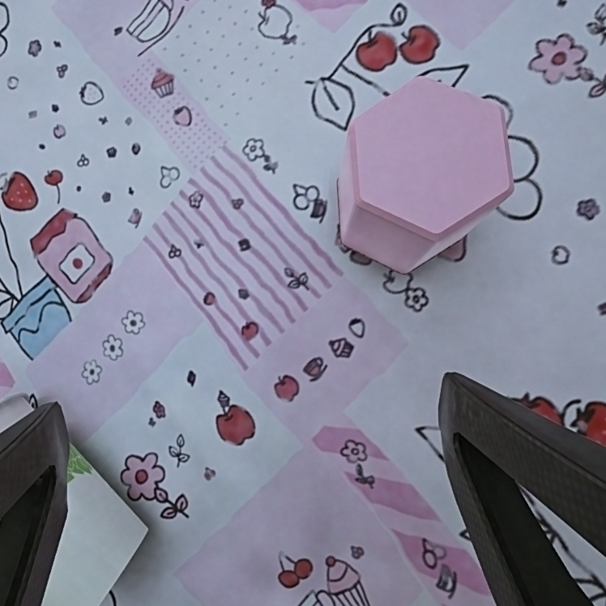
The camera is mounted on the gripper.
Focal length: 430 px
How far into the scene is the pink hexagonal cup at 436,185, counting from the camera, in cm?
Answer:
13.2
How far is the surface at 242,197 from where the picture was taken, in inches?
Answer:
9.4
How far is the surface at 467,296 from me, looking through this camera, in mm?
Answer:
229
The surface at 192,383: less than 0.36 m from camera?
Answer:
Yes.
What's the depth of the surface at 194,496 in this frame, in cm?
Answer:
28.1
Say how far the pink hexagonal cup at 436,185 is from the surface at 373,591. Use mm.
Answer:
228
